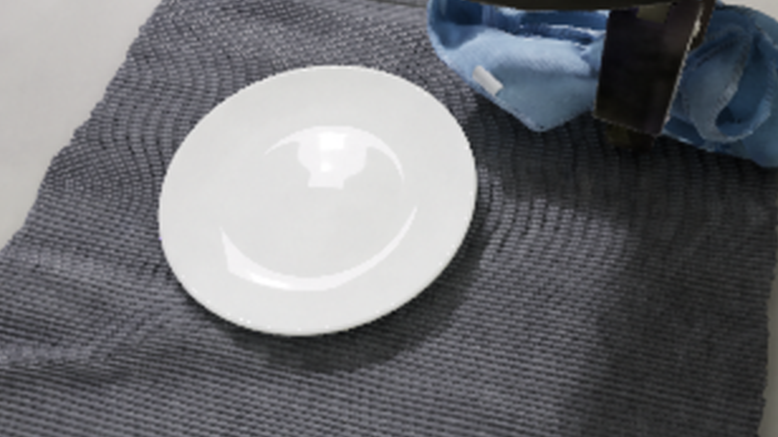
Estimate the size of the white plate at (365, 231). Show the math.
True span ~ 13.9 cm
Edges: (159, 200), (474, 200)
Span in the image = 474 - 159 = 315 px
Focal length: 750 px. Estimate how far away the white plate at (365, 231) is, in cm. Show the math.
Depth = focal length * true span / span in the image = 750 * 13.9 / 315 = 33.1 cm
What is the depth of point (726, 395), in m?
0.29
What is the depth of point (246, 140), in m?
0.35
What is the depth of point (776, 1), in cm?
39.9
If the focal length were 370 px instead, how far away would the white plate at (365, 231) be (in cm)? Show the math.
Depth = focal length * true span / span in the image = 370 * 13.9 / 315 = 16.3 cm
